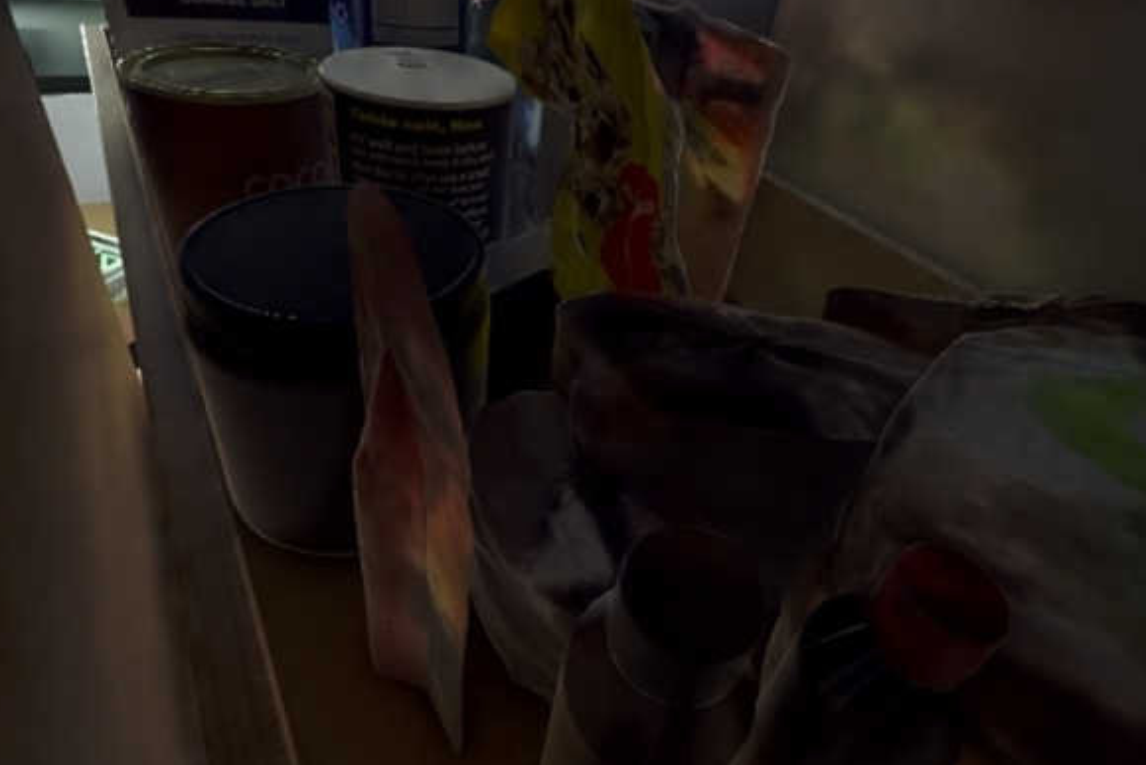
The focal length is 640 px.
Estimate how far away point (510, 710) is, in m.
0.202
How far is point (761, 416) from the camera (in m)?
0.190
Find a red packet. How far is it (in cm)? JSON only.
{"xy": [431, 574], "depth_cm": 16.2}
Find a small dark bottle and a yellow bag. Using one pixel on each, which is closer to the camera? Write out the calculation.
Small dark bottle: pixel (656, 738), depth ~ 12.3 cm
Yellow bag: pixel (579, 6), depth ~ 22.6 cm
Depths: 12.3 < 22.6
Closer to the camera: small dark bottle
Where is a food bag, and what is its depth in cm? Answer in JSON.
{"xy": [927, 325], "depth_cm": 23.8}
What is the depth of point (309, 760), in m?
0.184
